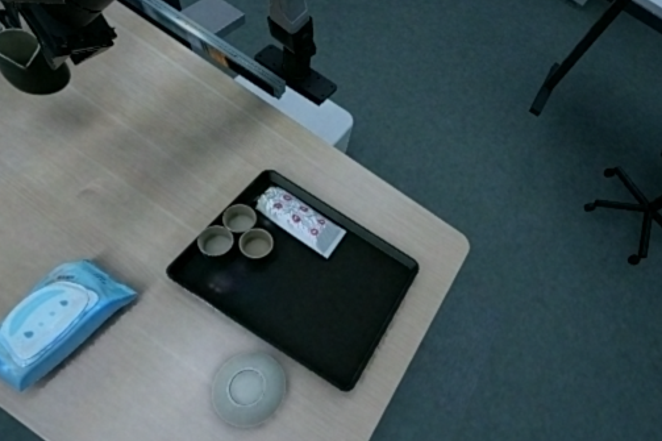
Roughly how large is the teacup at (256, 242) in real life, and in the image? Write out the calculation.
Actual size ≈ 6.4 cm
Edge pixels: (256, 229), (256, 264)
Size in the image = 264 - 229 = 35 px
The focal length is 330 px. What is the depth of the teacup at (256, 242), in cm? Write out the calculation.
Depth = focal length * actual size / size in the image = 330 * 6.4 / 35 = 60.3 cm
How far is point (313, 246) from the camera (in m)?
0.64
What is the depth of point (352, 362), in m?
0.58
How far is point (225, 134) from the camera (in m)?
0.71
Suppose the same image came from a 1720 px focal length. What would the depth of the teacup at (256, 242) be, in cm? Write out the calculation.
Depth = focal length * actual size / size in the image = 1720 * 6.4 / 35 = 314.5 cm
